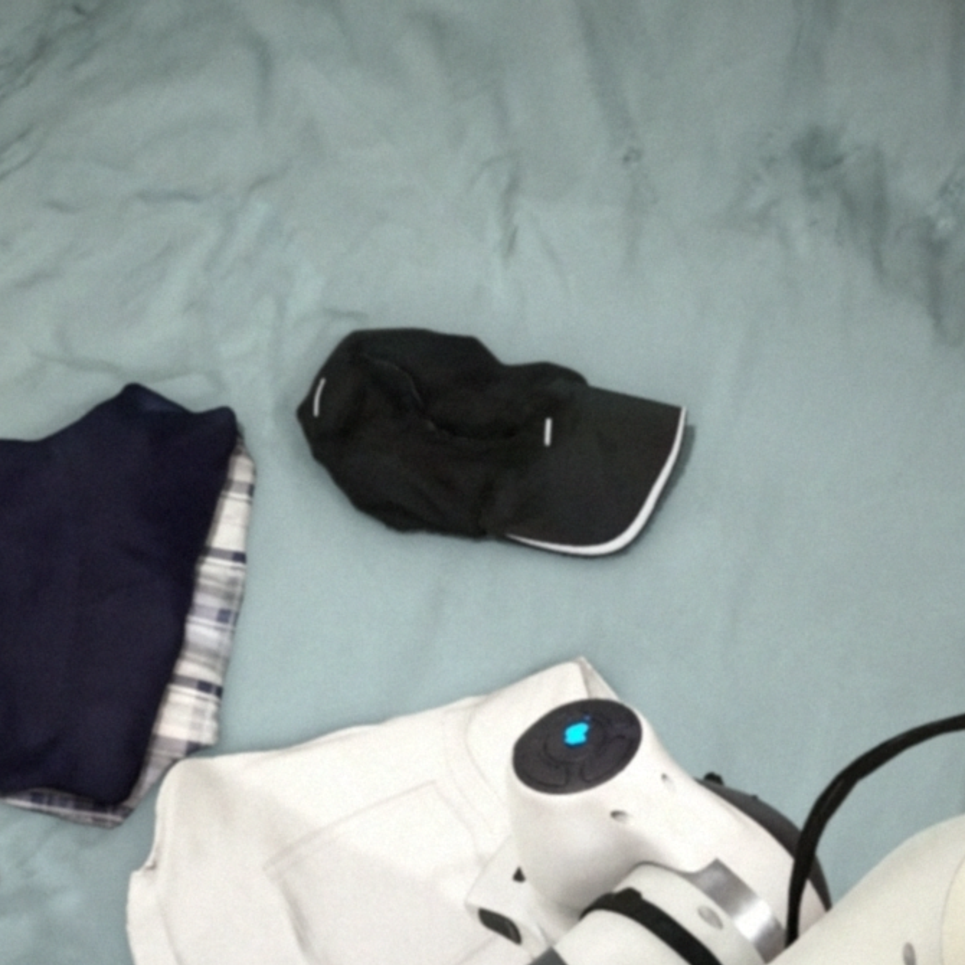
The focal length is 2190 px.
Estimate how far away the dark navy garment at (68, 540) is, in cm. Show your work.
True size ≈ 27.9 cm
Edge pixels: (2, 790), (106, 400)
Apparent size = √((106 − 2)² + (790 − 400)²) = 404 px
Depth = focal length × true size ÷ apparent size = 2190 × 27.9 ÷ 404 = 151.2 cm
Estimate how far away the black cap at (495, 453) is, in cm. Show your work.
True size ≈ 25.8 cm
Edge pixels: (308, 391), (656, 506)
Apparent size = √((656 − 308)² + (506 − 391)²) = 367 px
Depth = focal length × true size ÷ apparent size = 2190 × 25.8 ÷ 367 = 154.0 cm
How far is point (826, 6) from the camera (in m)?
1.701
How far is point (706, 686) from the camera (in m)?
1.492
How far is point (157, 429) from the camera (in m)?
1.533
